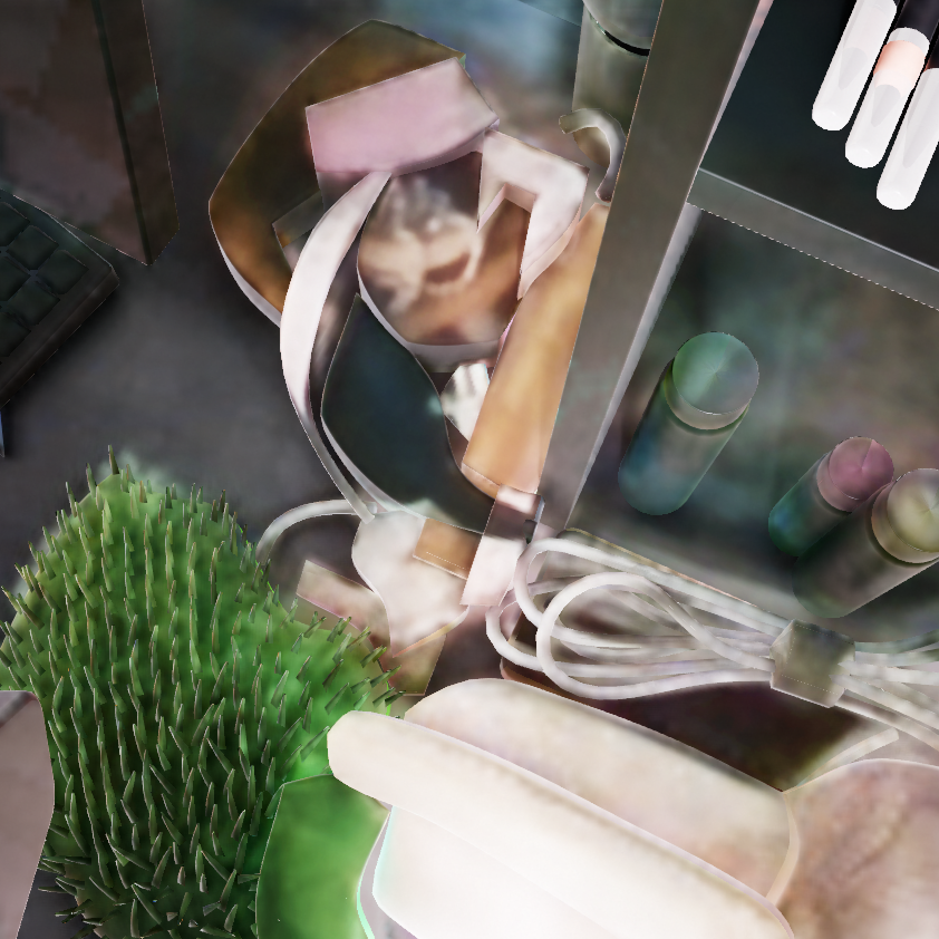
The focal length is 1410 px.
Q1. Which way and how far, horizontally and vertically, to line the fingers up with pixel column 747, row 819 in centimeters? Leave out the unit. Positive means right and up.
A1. 8.1, -23.4

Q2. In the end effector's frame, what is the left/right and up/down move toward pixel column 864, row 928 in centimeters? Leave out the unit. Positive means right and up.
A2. 11.2, -24.2

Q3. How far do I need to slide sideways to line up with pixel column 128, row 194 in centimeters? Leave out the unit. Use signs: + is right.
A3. -14.5

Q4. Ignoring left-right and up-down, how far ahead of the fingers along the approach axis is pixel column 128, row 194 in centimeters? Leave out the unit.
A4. 42.5

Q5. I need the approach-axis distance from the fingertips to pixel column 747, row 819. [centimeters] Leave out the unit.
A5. 35.4

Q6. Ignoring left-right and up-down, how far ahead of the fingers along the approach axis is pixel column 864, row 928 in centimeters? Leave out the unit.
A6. 30.0

